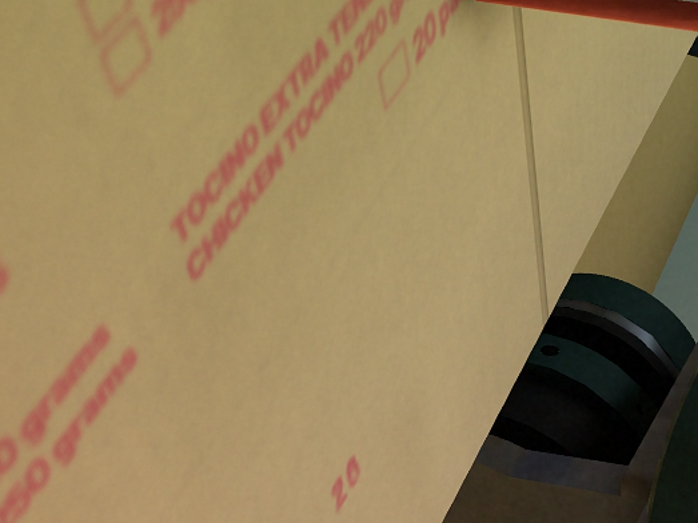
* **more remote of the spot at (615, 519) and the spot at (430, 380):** the spot at (615, 519)
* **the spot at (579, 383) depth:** 499 millimetres
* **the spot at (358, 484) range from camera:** 272 millimetres
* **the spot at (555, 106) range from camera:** 330 millimetres
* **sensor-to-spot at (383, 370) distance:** 269 millimetres
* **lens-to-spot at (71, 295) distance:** 165 millimetres
